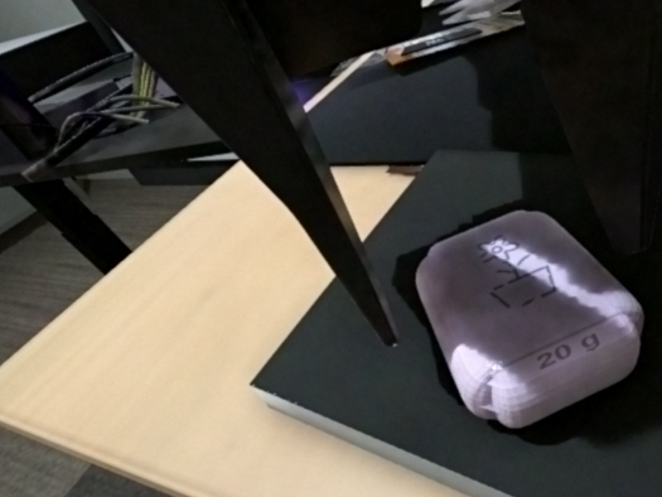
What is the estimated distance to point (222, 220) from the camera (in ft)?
0.864

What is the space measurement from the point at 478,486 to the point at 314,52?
11.7 centimetres

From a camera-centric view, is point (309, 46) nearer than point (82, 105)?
Yes

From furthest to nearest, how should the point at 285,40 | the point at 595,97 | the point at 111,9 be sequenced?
the point at 285,40, the point at 595,97, the point at 111,9

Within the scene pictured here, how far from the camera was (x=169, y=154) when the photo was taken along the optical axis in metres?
0.511

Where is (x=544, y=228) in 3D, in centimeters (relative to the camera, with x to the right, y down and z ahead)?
(6.0, -0.5, 10.1)

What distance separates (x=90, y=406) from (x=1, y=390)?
5.5 cm

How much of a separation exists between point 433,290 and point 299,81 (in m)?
0.503

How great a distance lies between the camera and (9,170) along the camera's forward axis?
2.070 ft

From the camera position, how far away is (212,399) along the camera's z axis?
15.9 centimetres

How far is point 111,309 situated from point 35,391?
4.3 cm

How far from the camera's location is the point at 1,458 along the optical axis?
1360 millimetres

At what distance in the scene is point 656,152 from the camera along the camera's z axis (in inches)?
2.68

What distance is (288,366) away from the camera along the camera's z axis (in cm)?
13.5

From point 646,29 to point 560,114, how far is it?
0.040m

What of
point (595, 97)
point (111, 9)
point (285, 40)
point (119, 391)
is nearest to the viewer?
point (111, 9)

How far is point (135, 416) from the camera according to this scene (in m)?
0.168

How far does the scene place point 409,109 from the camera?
0.938 feet

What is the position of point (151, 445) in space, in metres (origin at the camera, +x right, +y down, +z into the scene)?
(-0.054, 0.066, 0.155)

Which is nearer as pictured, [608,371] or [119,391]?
[608,371]

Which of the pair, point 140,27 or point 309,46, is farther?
point 309,46

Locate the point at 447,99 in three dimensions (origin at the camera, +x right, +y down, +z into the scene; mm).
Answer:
(87, -105, 277)

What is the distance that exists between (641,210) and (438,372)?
67 mm
